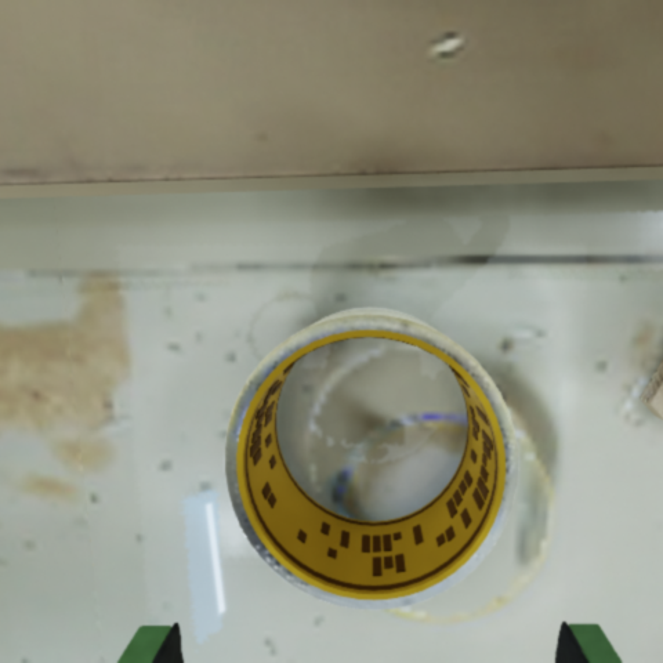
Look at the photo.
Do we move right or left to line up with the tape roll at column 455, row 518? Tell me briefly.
Right, that's it.

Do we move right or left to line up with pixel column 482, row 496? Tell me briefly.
Right, that's it.

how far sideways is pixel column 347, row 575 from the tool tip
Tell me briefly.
0.8cm left to line up with pixel column 347, row 575.

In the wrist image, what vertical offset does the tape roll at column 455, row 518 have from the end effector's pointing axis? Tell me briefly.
Roughly 0.8cm up.

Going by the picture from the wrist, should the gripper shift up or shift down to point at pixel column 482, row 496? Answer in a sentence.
The gripper should go up.

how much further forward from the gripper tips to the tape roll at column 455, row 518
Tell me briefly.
3.1cm or so.

